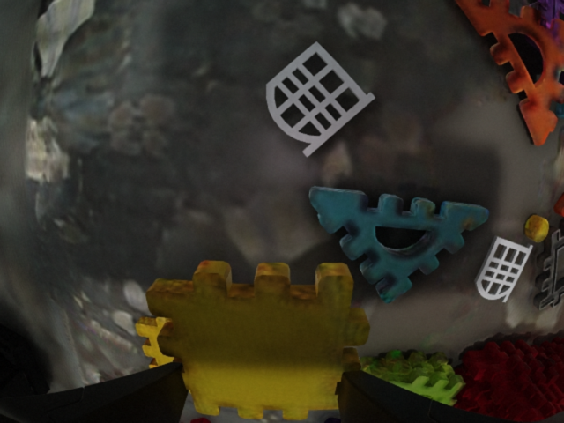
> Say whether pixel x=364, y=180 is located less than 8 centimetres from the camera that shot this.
No
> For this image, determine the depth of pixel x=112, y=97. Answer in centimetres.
9.7 centimetres
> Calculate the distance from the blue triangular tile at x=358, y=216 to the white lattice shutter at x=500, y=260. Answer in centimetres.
7.9 centimetres
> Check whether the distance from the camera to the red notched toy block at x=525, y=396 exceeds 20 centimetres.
No
